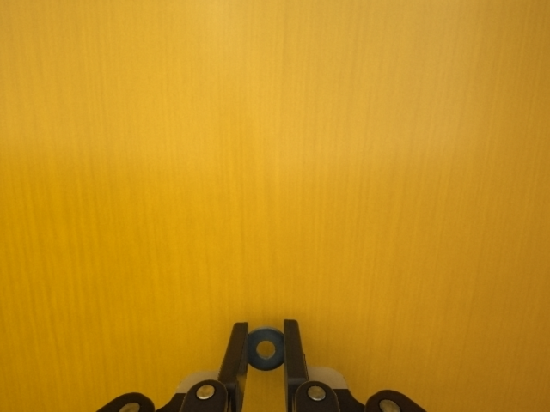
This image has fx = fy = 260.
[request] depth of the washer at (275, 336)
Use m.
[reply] Estimated at 0.117 m.
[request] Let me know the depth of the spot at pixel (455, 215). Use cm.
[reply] Its depth is about 13.3 cm.
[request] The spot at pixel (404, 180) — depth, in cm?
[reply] The spot at pixel (404, 180) sits about 13.1 cm away.
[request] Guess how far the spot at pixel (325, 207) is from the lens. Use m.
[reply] Somewhere near 0.133 m.
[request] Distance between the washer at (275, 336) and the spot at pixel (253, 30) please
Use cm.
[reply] 14.1 cm
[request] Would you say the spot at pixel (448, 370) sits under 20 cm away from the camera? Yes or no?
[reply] yes
